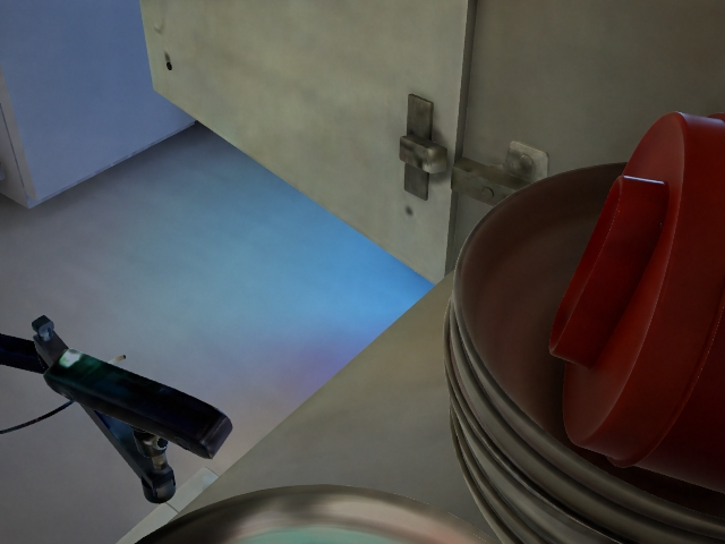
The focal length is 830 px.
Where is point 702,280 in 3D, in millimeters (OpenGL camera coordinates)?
(94, -2, -229)

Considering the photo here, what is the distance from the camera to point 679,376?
0.23 meters

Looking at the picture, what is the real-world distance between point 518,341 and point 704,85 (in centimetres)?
15.0

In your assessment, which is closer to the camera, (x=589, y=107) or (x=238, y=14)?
(x=589, y=107)

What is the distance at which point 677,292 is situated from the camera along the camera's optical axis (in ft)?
0.76

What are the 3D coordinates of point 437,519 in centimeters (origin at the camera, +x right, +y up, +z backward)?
(2.5, -8.4, -28.2)

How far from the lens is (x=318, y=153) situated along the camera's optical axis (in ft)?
1.93

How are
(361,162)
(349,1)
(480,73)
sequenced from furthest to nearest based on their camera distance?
(361,162)
(349,1)
(480,73)

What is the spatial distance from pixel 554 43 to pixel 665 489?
0.22 m

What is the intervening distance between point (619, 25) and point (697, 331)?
0.669 ft

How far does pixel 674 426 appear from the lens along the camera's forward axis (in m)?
0.24

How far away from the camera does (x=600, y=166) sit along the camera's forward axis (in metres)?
0.35

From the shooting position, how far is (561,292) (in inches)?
13.93

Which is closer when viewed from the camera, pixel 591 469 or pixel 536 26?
pixel 591 469

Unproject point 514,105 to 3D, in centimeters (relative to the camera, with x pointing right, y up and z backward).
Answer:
(8.1, 8.8, -44.2)

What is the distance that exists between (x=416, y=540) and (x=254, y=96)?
42.0 centimetres

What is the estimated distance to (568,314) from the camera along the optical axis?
1.019 ft

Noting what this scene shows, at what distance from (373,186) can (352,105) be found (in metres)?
0.06

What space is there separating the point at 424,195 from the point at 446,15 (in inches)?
4.53

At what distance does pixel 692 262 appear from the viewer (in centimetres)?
23.0

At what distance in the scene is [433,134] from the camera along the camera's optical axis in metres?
0.49

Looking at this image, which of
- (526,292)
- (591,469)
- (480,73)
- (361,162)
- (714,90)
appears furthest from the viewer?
(361,162)

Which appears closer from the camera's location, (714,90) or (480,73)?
(714,90)
